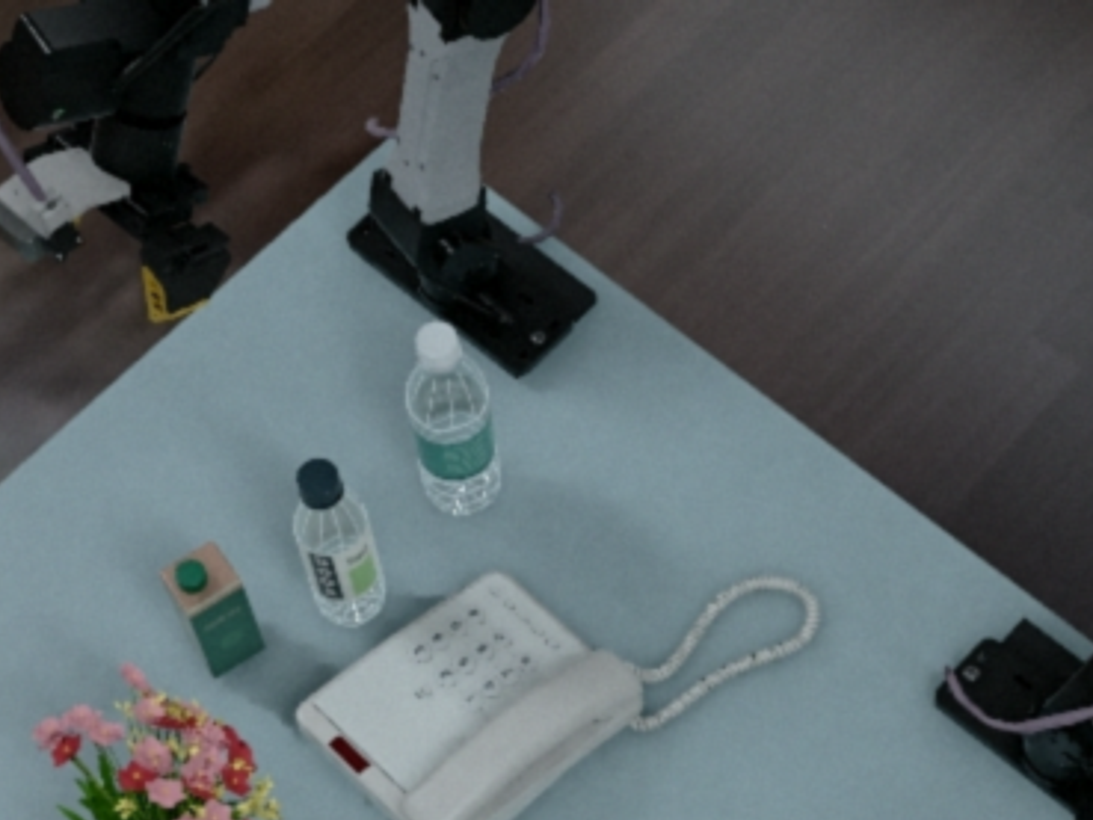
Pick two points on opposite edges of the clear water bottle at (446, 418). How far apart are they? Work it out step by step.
Physical size ≈ 6.0 cm
Edges: (411, 424), (491, 411)
Apparent size = √((491 - 411)² + (424 - 411)²) = 81 px
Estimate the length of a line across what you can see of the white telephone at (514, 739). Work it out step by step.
Physical size ≈ 4.2 cm
Edges: (497, 716), (532, 763)
Apparent size = √((532 - 497)² + (763 - 716)²) = 59 px
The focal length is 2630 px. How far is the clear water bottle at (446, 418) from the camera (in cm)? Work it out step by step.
Depth = focal length · physical size / apparent size = 2630 · 6.0 / 81 = 194.8 cm
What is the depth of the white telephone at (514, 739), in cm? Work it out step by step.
Depth = focal length · physical size / apparent size = 2630 · 4.2 / 59 = 187.2 cm
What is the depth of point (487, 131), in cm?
312.1
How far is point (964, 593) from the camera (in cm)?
201.8
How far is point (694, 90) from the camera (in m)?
3.138
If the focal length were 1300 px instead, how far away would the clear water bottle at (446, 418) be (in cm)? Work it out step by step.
Depth = focal length · physical size / apparent size = 1300 · 6.0 / 81 = 96.3 cm
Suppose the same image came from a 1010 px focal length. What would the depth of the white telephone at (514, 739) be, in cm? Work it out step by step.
Depth = focal length · physical size / apparent size = 1010 · 4.2 / 59 = 71.9 cm
